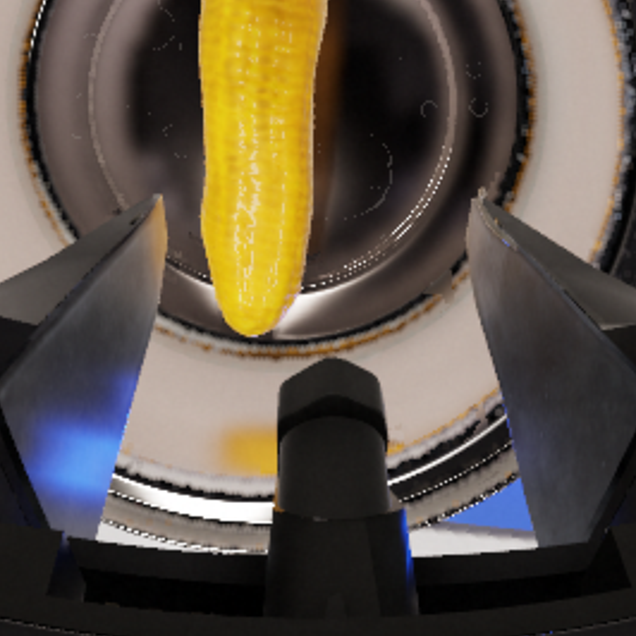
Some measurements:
[INFO] farther target (the spot at (481,147), the corn cob at (254,70)): The spot at (481,147).
[INFO] farther target (the spot at (515,8), the spot at (37,352)): The spot at (515,8).
[INFO] farther target (the spot at (565,213), the spot at (371,448)): The spot at (565,213).
[INFO] farther target (the spot at (280,163), the spot at (139,343)): The spot at (280,163).
